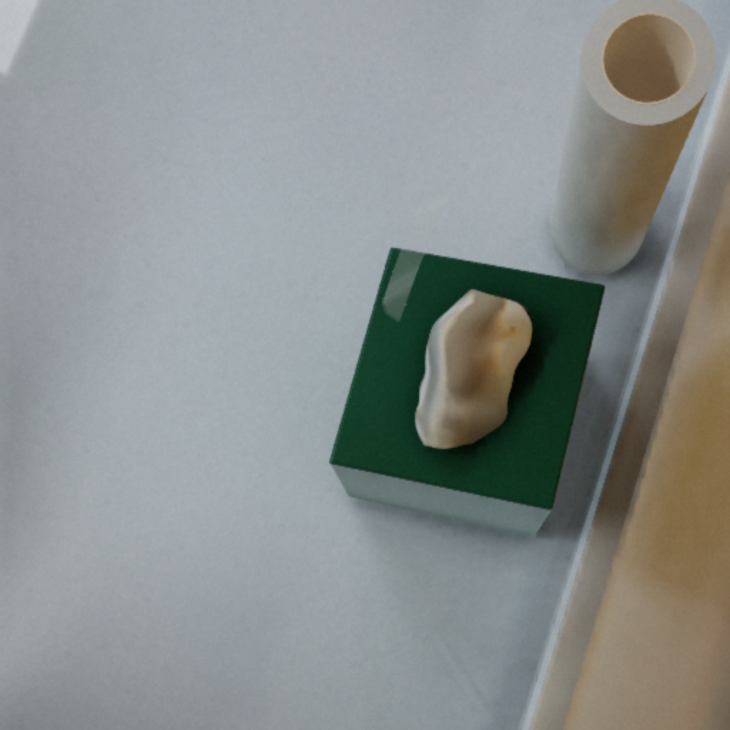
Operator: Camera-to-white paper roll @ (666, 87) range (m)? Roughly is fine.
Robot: 0.57
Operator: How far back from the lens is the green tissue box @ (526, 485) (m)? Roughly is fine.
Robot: 0.57
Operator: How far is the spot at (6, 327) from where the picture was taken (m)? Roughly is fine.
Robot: 0.73
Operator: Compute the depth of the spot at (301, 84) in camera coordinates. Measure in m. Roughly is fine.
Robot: 0.76
